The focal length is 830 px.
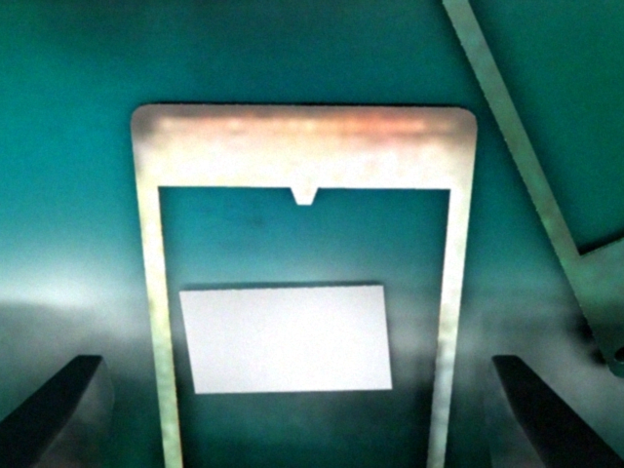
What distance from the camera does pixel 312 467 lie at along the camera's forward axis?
0.151m

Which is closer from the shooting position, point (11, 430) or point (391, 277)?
point (11, 430)

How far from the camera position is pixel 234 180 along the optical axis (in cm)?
12.3

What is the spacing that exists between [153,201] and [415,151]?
40mm

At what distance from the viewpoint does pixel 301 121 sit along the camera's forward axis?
0.388 feet

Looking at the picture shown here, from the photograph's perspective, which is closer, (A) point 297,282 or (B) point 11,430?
(B) point 11,430

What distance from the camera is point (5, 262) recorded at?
13.2cm

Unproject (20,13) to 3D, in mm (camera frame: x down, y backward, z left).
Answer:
(-30, -114, 40)

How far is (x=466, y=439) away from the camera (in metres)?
0.147

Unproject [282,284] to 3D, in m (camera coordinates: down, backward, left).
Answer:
(0.008, -0.133, 0.005)

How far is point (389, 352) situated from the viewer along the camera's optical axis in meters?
0.139

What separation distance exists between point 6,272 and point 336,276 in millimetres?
53

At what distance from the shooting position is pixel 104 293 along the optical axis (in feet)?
0.441

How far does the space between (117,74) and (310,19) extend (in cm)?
2.8

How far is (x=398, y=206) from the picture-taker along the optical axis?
0.127 m

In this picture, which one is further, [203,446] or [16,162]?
[203,446]
